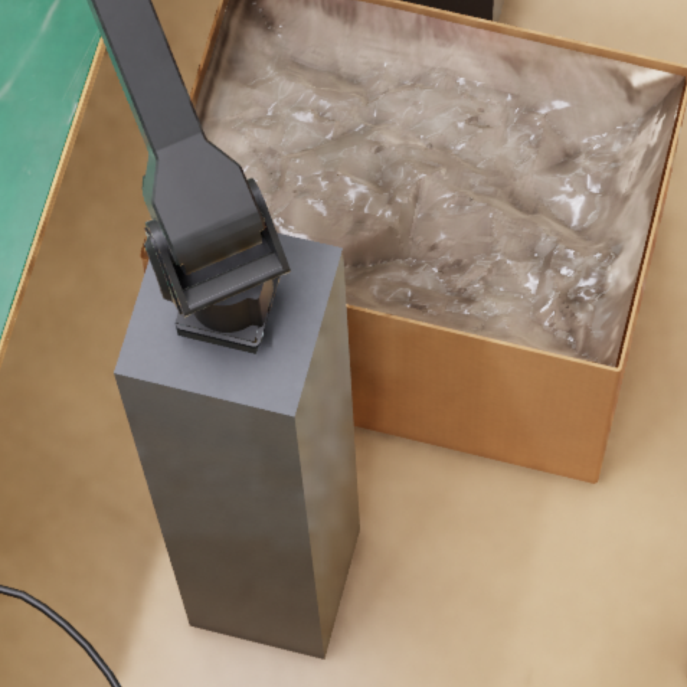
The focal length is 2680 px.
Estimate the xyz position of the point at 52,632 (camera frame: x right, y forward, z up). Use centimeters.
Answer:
(-29.2, 269.7, -29.0)

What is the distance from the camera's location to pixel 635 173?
254.9 centimetres

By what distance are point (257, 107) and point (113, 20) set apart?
2.400 ft

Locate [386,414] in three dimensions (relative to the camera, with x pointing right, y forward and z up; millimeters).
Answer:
(43, 2701, -71)

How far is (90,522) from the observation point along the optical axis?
8.981 ft

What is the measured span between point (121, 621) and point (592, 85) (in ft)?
2.335

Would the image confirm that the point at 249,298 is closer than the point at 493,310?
Yes

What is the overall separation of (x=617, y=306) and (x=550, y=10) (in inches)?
22.21

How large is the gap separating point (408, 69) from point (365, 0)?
8.5 centimetres

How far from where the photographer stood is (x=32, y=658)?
268.8 cm

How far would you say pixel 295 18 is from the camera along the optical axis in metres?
2.599

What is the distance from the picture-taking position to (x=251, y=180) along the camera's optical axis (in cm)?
190.8

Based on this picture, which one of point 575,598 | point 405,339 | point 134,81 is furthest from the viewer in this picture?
point 575,598

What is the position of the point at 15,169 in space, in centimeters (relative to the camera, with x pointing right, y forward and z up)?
(-25.2, 206.5, 13.4)

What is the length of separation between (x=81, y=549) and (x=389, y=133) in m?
0.537

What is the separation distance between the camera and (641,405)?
9.080ft

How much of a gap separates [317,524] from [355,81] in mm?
518

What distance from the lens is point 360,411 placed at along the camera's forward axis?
8.903 feet

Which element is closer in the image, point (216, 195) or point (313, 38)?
point (216, 195)

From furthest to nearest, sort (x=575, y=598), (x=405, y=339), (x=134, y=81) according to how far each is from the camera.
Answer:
(x=575, y=598) > (x=405, y=339) > (x=134, y=81)

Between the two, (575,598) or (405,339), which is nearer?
(405,339)

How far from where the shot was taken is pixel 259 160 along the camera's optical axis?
8.431 feet

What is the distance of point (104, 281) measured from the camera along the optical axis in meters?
2.831
